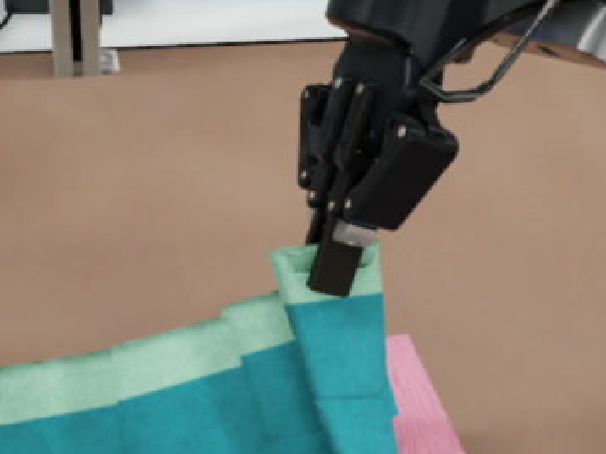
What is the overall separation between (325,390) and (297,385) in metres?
0.021

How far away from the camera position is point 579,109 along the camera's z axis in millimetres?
1085

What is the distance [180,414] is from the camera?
58.5cm

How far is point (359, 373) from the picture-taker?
58.5 centimetres

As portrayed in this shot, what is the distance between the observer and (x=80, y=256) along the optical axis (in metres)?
0.884

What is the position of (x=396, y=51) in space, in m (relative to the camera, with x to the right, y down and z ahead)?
(0.044, -0.081, 0.535)

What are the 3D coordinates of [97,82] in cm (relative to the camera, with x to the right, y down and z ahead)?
(-18.3, -12.9, 104.2)

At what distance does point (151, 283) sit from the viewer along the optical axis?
0.872 m

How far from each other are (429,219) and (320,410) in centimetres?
40.0

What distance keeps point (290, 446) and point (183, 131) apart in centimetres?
46.6

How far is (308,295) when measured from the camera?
0.572m

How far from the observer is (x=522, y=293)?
0.897m

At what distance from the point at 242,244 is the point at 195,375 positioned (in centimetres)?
32.8

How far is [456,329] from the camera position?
863mm

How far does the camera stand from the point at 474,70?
43.86 inches

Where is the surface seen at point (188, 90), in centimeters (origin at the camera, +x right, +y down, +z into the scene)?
(-10.3, -12.2, 104.6)
